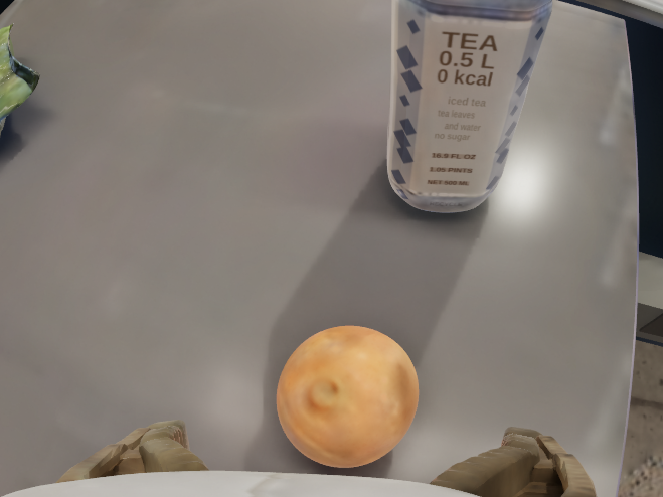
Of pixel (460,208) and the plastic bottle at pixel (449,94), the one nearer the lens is the plastic bottle at pixel (449,94).
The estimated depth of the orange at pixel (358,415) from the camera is seventeen centimetres.
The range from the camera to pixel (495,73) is eighteen centimetres.
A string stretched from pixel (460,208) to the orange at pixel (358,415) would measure thirteen centimetres.
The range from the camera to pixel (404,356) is nineteen centimetres.
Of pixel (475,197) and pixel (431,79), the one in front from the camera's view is pixel (431,79).
